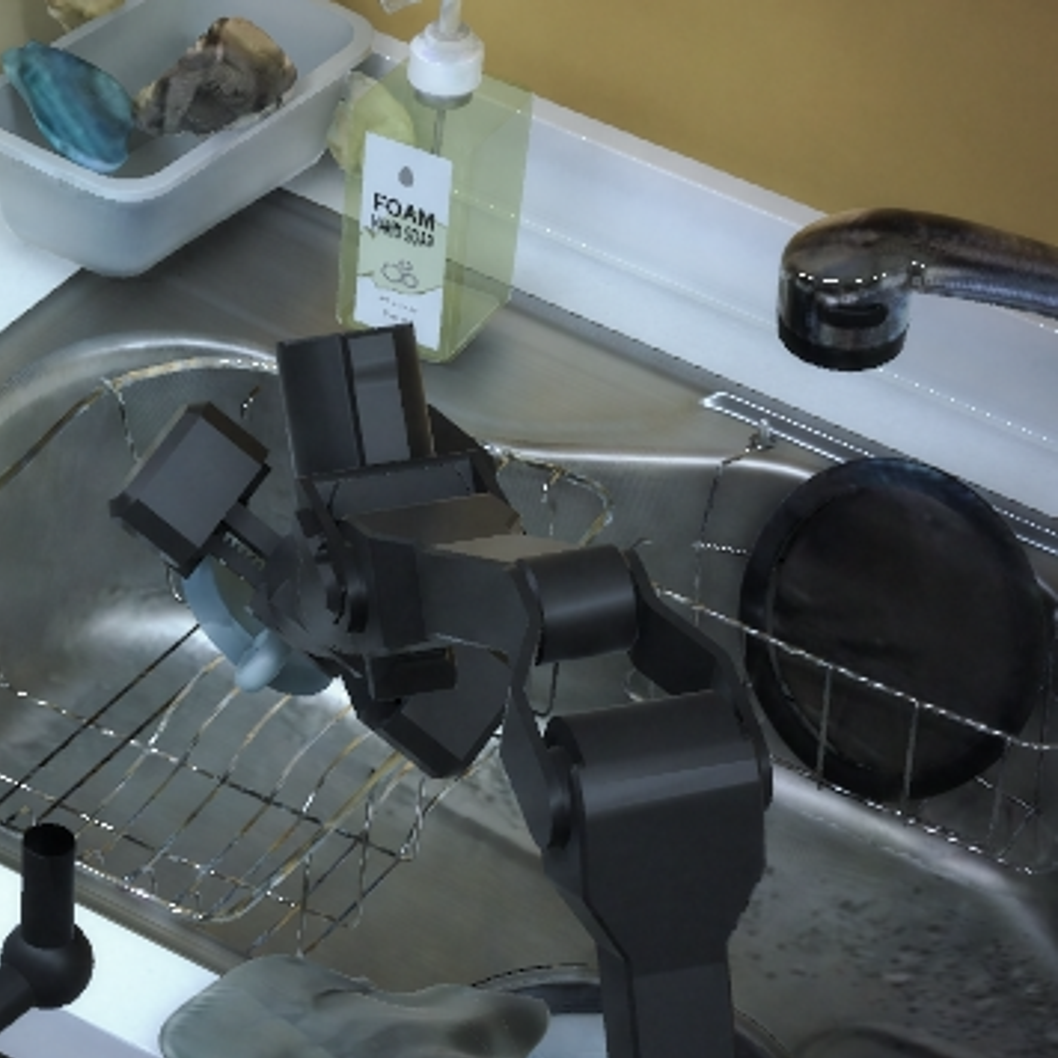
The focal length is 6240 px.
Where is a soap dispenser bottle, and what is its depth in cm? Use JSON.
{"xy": [447, 212], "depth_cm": 292.5}
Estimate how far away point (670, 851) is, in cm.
219.0
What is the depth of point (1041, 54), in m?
2.855
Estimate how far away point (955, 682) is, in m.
2.892
